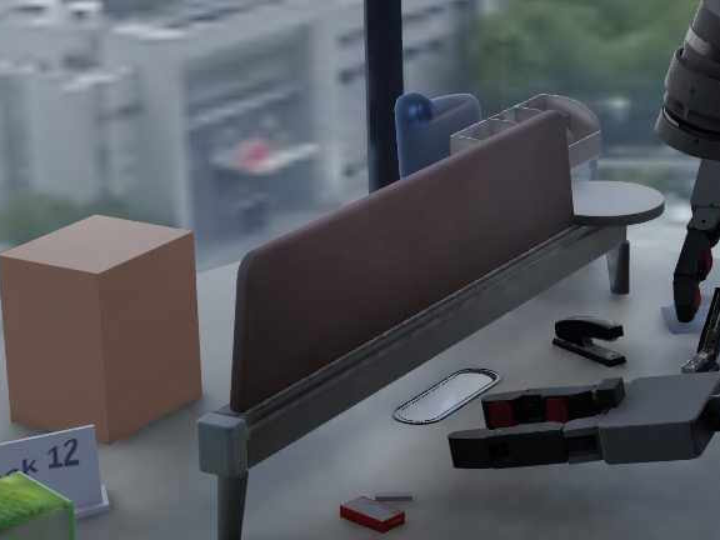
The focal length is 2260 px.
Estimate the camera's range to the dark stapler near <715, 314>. 10.2 ft from the camera.
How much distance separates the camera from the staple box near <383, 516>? Roughly 8.5 ft.
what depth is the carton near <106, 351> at I'd say 9.3 ft.
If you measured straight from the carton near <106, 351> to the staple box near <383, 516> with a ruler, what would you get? 1.5 ft or so.
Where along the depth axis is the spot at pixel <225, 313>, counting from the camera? I'd say 11.0 ft.
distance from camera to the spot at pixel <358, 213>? Roughly 8.9 ft from the viewpoint.
